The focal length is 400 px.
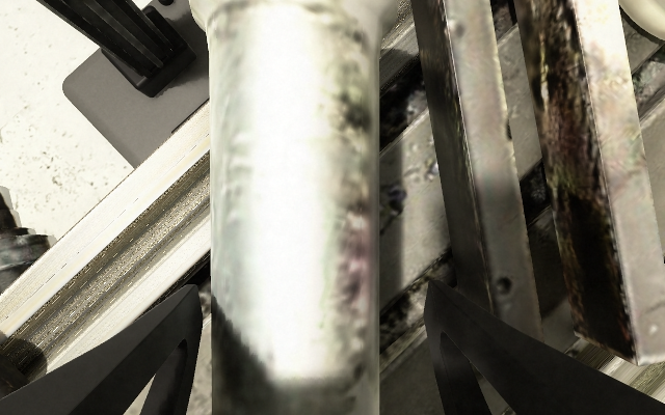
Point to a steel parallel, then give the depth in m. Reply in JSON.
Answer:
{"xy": [601, 99], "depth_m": 0.124}

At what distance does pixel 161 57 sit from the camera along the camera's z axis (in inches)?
35.66

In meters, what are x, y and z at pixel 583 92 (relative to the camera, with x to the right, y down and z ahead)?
(0.079, -0.036, 0.126)

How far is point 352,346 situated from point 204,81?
40.07 inches

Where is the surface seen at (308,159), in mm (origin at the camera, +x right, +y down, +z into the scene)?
(-6, -12, 97)

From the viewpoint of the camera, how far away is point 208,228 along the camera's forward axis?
0.150 m

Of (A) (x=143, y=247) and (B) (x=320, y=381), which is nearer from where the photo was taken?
(B) (x=320, y=381)

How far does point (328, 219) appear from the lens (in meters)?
0.099

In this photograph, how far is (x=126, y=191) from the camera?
0.485 ft

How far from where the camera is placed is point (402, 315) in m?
0.167

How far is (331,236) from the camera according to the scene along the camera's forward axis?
0.099 metres

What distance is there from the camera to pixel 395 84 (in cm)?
16.4

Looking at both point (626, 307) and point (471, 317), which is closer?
point (471, 317)

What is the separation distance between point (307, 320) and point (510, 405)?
4.7cm

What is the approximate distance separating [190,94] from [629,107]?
39.92 inches

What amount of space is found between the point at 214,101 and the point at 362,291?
64 mm

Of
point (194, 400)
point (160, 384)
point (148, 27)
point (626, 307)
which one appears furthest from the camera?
point (148, 27)

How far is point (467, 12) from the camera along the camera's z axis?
0.399 feet
